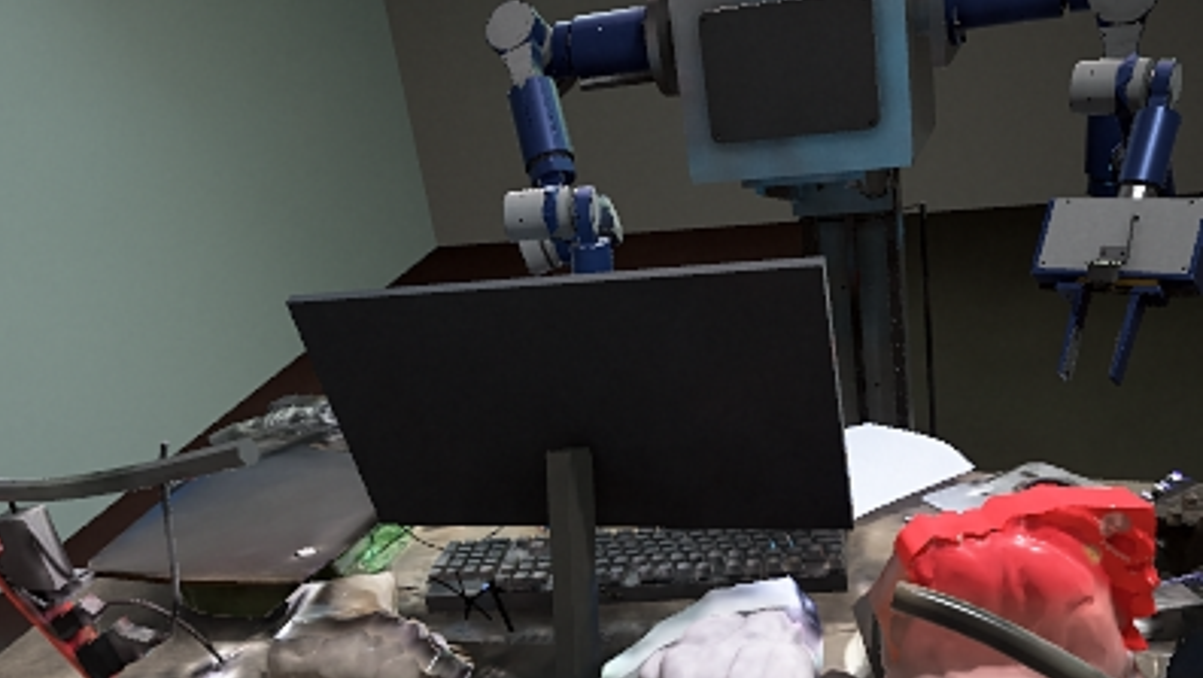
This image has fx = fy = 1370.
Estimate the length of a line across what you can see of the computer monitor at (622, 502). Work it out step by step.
Actual span ~ 48.2 cm
Edges: (380, 520), (849, 486)
Apparent span = sqrt((849 - 380)**2 + (520 - 486)**2) = 470 px
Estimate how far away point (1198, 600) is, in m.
1.16
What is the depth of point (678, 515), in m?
1.31
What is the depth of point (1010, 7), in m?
1.59
